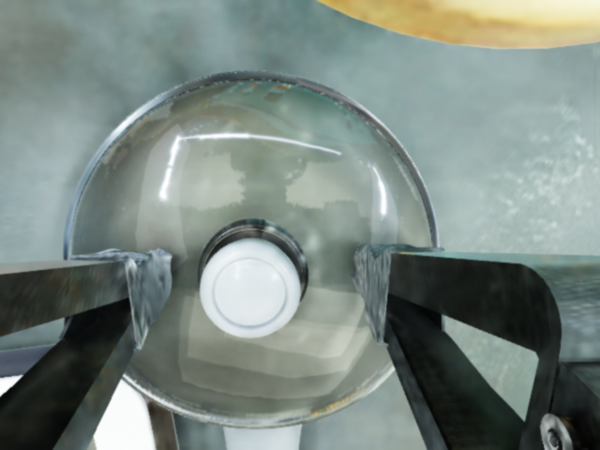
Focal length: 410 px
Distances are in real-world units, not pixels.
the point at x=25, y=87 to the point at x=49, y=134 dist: 2cm
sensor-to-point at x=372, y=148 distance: 12cm
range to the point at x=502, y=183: 17cm
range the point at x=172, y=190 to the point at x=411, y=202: 7cm
